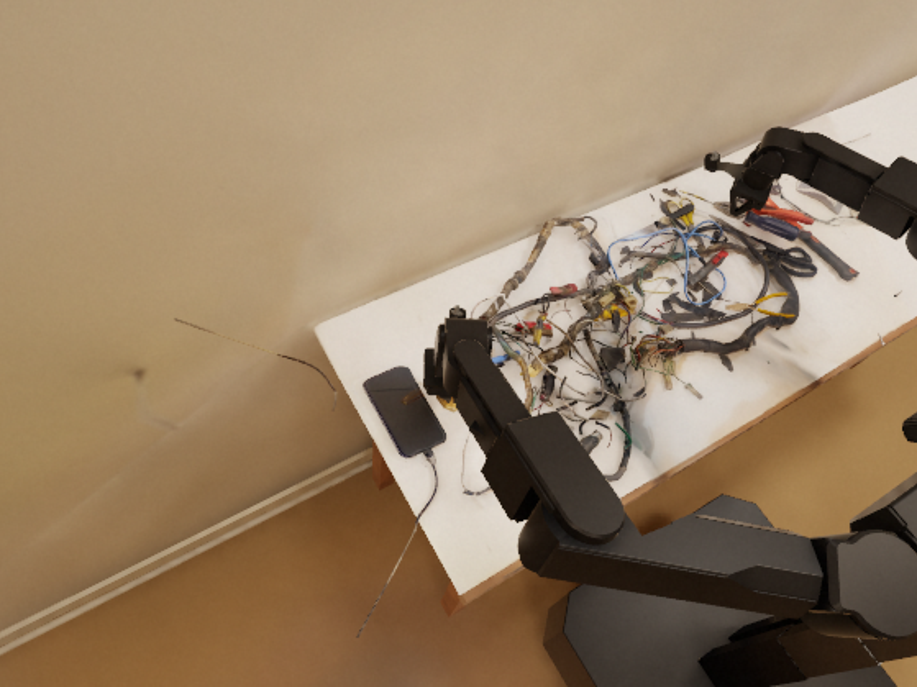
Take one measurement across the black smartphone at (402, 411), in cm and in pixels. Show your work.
Real size ≈ 8.4 cm
Edges: (382, 423), (426, 399)
Size in the image = √((426 - 382)² + (423 - 399)²) = 50 px
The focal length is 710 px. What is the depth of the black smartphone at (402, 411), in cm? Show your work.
Depth = focal length × real size / size in the image = 710 × 8.4 / 50 = 119.3 cm
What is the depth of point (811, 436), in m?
2.191
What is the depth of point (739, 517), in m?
1.760
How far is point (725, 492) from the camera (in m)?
2.060
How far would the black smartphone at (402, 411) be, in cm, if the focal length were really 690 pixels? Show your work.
Depth = focal length × real size / size in the image = 690 × 8.4 / 50 = 115.9 cm
